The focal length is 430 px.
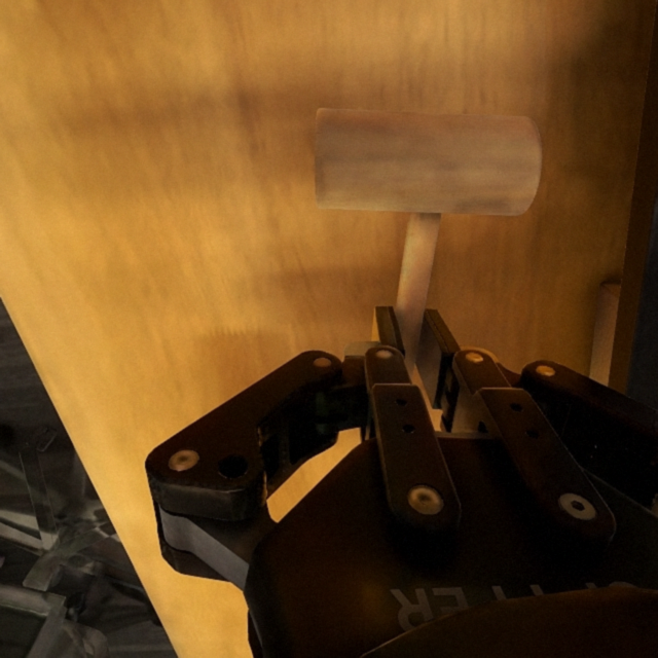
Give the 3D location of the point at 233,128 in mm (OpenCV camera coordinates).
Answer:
(-40, -84, 180)

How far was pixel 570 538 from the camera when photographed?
2.69 inches

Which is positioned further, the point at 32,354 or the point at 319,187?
the point at 32,354

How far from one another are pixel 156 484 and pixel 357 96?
0.527 ft

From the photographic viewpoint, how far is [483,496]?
0.264ft

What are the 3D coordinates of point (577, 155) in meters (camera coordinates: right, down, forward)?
(0.104, -0.073, 0.180)

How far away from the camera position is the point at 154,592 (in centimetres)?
32.2

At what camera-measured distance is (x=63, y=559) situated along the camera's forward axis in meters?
1.21

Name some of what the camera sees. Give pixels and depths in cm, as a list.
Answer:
- wooden mallet [413, 146]: 11.8 cm

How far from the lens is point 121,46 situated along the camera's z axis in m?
0.17

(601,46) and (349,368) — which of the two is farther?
(601,46)

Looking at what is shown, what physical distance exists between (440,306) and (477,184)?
97mm

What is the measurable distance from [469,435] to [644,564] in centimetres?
3.7

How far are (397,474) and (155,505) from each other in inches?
1.99

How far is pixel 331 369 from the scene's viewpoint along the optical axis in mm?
116

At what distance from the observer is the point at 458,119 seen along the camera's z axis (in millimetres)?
123

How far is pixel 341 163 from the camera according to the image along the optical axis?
119 millimetres
